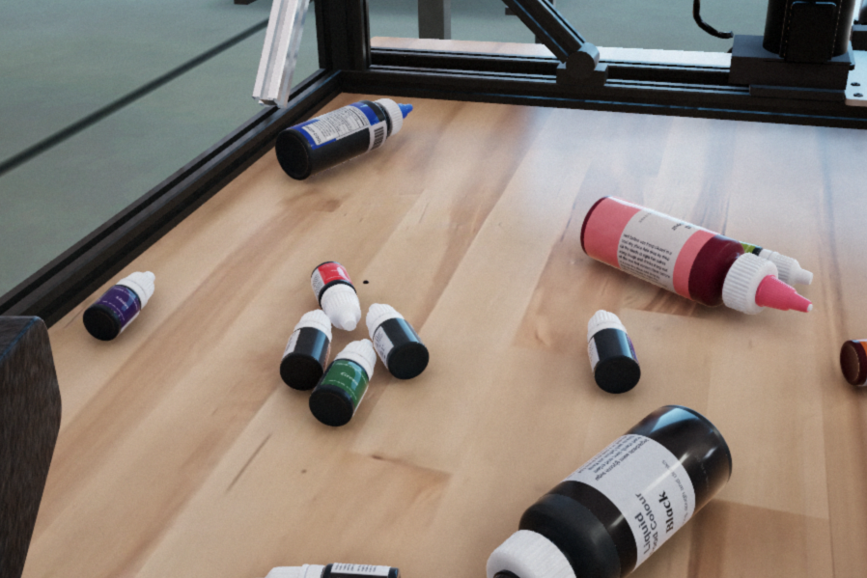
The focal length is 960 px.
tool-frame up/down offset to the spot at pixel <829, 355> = down by 20.4 cm
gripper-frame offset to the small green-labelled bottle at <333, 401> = left by 3.3 cm; down by 19.9 cm; forward by 25.1 cm
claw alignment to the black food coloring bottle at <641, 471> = right by 7.2 cm; down by 17.0 cm
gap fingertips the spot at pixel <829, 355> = 40.1 cm
